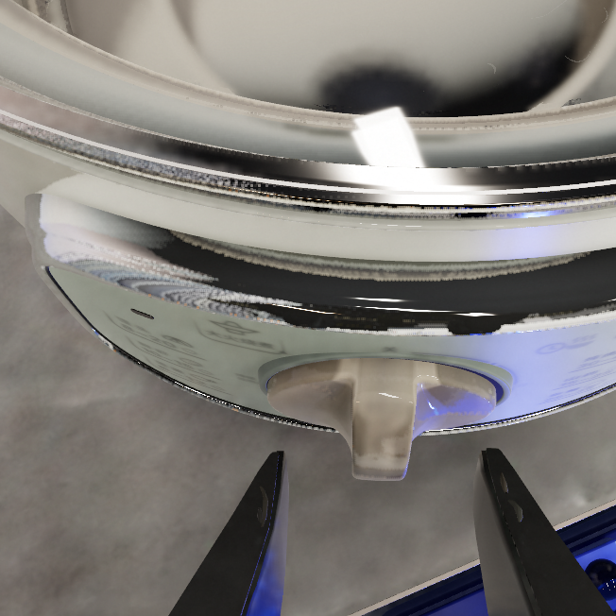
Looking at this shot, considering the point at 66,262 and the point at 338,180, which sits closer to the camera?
the point at 338,180

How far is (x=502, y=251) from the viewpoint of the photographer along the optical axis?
0.083 metres

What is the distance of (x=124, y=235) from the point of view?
3.64 inches

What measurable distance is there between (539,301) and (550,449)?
125 millimetres

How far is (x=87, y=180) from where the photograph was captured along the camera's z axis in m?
0.085

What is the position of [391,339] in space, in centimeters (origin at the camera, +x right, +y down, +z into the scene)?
(1.2, 0.4, 9.3)

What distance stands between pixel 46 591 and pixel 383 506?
0.097m

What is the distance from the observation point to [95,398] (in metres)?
0.209

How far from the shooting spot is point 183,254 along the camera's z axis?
0.297 feet

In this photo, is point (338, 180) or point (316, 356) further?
point (316, 356)

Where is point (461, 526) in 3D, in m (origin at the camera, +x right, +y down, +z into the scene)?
(0.044, 0.062, 0.192)

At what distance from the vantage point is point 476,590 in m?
0.740

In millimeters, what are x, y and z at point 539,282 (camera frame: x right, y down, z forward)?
(29, -3, 86)

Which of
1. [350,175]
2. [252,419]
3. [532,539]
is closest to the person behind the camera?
[350,175]

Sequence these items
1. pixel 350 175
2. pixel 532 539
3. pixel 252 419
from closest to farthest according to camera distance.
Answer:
1. pixel 350 175
2. pixel 532 539
3. pixel 252 419

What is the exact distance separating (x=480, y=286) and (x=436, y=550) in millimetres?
128

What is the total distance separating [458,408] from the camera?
4.40 inches

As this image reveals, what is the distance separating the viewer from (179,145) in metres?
0.070

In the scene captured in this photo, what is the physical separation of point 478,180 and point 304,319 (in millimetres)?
31

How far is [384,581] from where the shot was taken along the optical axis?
19.0cm

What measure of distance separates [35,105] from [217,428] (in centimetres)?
14.4

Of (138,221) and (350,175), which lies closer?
(350,175)

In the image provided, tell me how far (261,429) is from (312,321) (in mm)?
121
